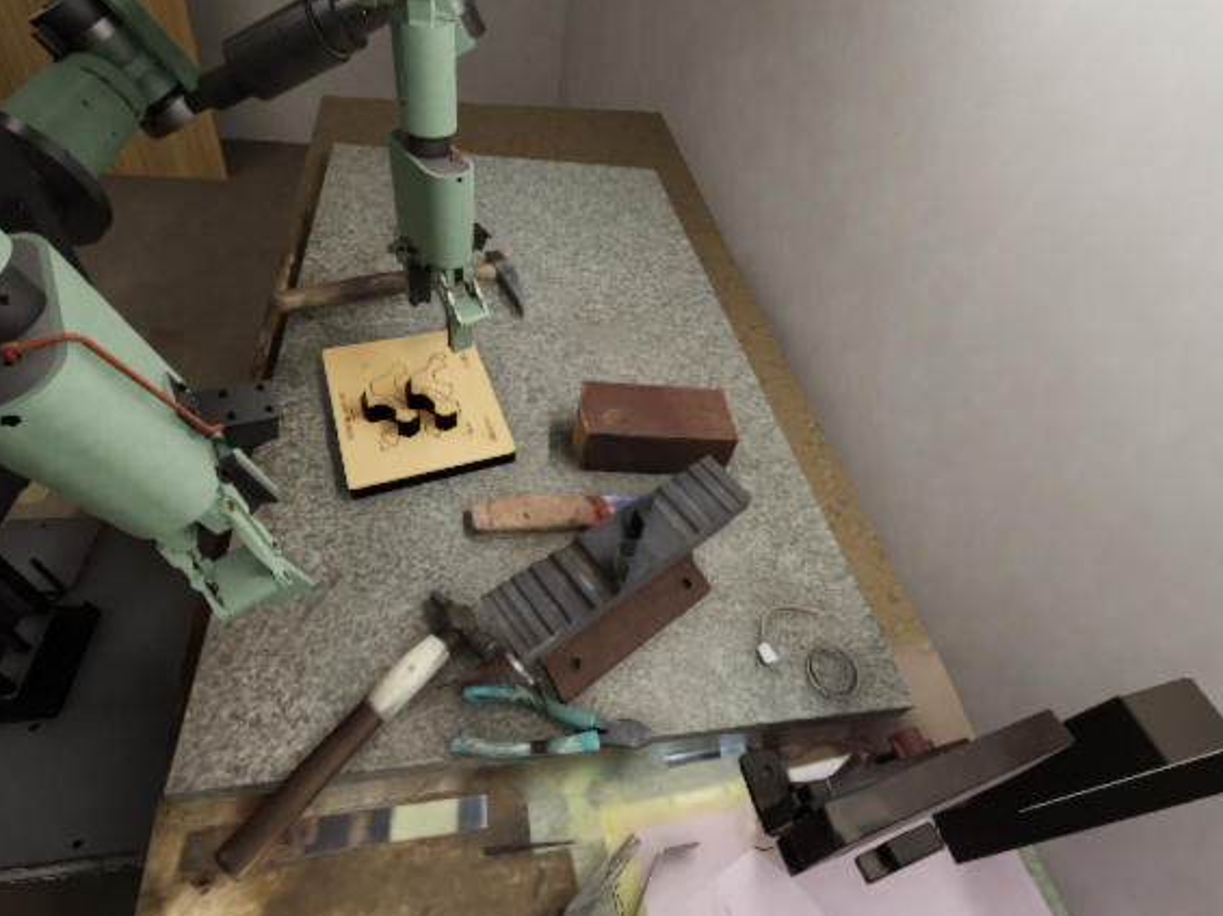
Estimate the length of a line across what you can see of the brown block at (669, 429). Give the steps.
Real span ~ 16.9 cm
Edge pixels: (576, 425), (737, 433)
Apparent span = sqrt((737 - 576)**2 + (433 - 425)**2) = 161 px
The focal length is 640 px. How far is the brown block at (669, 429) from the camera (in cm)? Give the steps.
Distance from the camera = focal length * real span / apparent span = 640 * 16.9 / 161 = 67.2 cm
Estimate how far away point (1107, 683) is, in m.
0.468
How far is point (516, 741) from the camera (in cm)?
49.0
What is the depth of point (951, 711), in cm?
60.1
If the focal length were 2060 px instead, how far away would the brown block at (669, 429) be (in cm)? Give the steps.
Distance from the camera = focal length * real span / apparent span = 2060 * 16.9 / 161 = 216.2 cm
